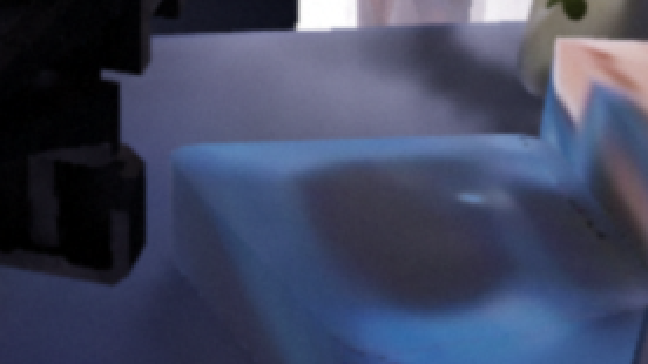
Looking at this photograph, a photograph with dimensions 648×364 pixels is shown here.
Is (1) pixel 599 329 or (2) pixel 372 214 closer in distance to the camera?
(1) pixel 599 329

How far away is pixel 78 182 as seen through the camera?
0.474m

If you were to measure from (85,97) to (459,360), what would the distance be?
6.98 inches

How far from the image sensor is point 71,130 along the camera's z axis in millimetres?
410

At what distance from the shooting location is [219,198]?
574 millimetres

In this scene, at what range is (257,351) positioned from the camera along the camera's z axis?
56.5cm

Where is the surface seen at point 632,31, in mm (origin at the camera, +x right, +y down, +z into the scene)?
(151, -73, 693)

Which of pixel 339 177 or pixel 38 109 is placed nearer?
pixel 38 109

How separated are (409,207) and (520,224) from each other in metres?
0.045

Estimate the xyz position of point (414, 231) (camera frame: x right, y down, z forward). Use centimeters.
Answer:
(3.6, 2.0, 56.4)

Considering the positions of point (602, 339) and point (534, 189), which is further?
point (534, 189)

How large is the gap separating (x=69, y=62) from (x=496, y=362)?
19.2 cm

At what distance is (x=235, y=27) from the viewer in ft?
2.761

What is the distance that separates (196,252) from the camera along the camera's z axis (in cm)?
59.4

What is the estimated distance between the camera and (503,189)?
0.594 m

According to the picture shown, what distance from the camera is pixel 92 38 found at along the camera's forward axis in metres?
0.436

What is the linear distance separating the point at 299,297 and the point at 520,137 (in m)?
0.157
